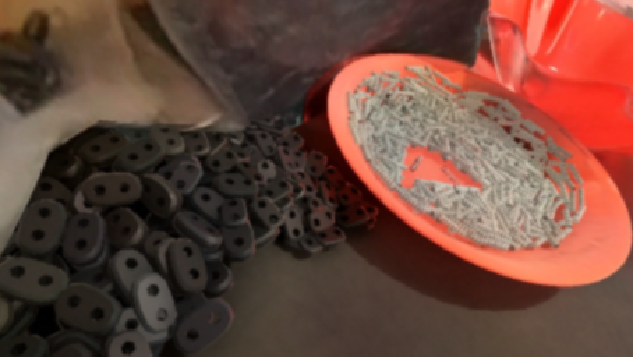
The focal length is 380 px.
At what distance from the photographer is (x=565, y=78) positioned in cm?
26.3

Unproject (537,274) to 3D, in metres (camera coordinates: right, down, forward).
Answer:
(0.104, 0.045, 0.183)

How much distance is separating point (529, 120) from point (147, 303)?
11.31 inches

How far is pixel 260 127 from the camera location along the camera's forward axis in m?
0.22

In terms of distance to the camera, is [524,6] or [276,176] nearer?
[276,176]

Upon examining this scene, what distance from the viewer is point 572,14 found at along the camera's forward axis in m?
0.41

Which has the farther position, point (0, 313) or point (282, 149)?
point (282, 149)

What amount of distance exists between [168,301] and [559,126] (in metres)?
0.30

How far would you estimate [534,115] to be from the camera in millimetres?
299

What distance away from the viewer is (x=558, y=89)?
27.6 centimetres

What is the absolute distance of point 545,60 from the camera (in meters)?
0.41

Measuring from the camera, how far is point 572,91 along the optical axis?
269 mm

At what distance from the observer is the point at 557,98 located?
0.932 feet

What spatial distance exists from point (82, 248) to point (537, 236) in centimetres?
23.4

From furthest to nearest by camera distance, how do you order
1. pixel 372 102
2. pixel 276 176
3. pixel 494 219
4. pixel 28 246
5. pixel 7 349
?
pixel 372 102 > pixel 494 219 > pixel 276 176 > pixel 28 246 > pixel 7 349

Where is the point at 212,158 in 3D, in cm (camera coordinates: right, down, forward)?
(-5.1, -1.0, 18.4)

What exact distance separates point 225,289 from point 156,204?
0.05m
